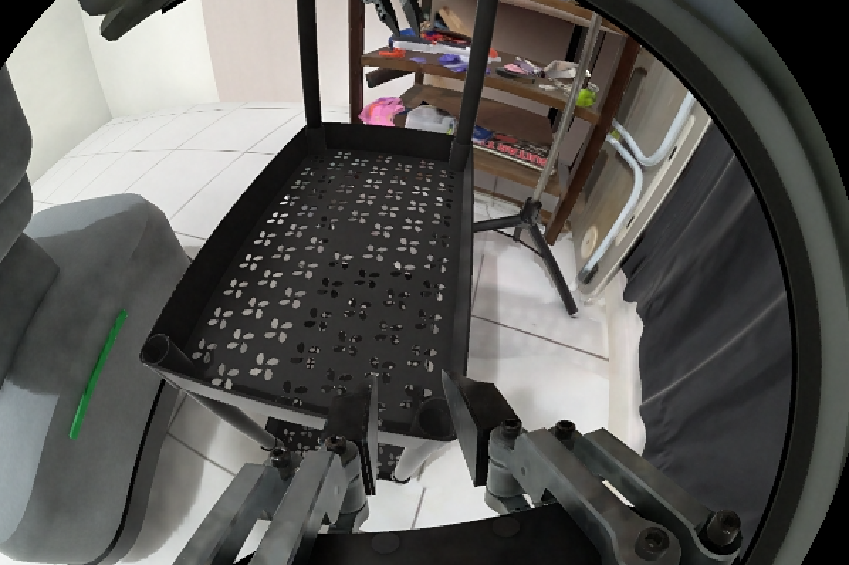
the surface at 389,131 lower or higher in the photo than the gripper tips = higher
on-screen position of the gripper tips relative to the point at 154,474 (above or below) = above
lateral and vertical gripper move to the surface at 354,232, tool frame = left by 37 millimeters; up by 67 millimeters
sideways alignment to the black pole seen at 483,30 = right by 76 millimeters
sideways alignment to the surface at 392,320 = left by 5 millimeters
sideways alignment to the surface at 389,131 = left by 6 millimeters
